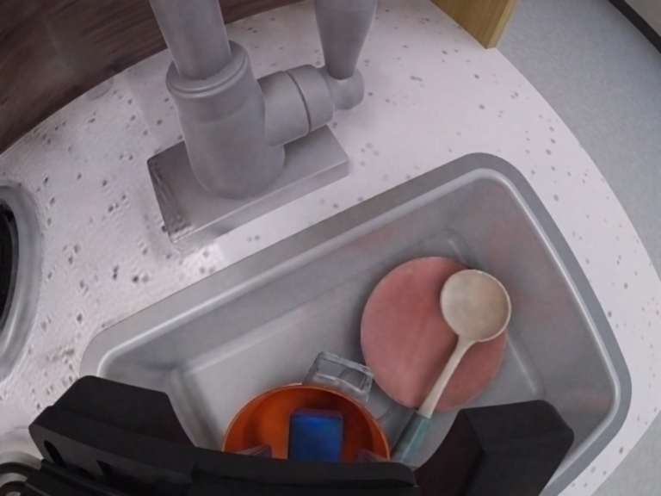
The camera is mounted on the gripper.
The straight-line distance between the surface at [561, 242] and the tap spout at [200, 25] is 190 mm.
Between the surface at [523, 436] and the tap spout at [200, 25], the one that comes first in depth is the surface at [523, 436].
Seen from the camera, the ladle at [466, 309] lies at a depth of 207 mm.
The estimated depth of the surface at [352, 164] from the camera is 169 mm.
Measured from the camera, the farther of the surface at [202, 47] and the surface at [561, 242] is the surface at [561, 242].
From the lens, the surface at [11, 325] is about 125 mm away.
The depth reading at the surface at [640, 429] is 124 mm.
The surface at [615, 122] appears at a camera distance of 997 mm.
